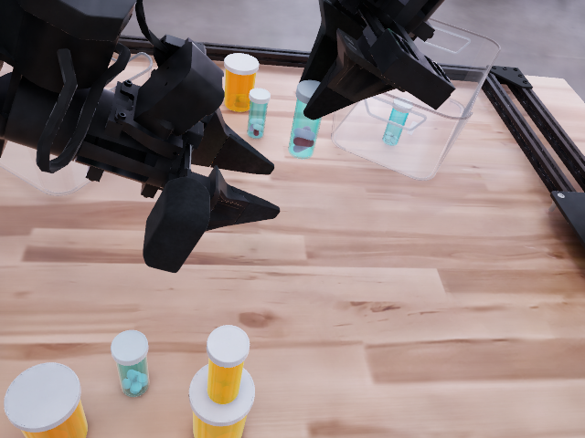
| depth at the small orange medicine bottle at [219, 377] | 0.32 meters |
| point [143, 109] vs the teal medicine bottle at [299, 142] closest | Point [143, 109] |
| estimated 3D distance, point [205, 173] to the teal medicine bottle at [299, 142] | 0.22 meters |
| camera-nearest of point [205, 173] and point [181, 419] | Point [181, 419] |
| point [564, 241] z distance from camera | 0.62 meters |
